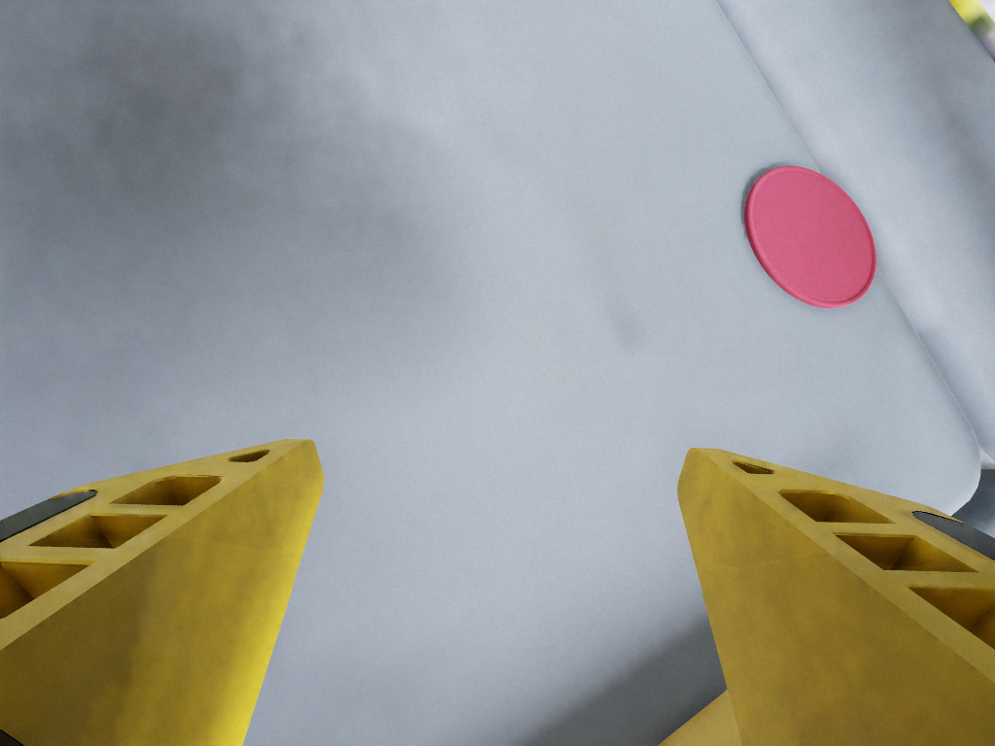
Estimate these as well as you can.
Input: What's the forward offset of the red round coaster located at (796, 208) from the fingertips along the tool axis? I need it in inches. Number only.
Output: 7.9
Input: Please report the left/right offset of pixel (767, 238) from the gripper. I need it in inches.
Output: 5.7 to the right
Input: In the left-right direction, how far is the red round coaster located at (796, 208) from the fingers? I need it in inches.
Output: 6.6 to the right
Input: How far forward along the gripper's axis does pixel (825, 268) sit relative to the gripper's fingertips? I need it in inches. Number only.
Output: 7.0
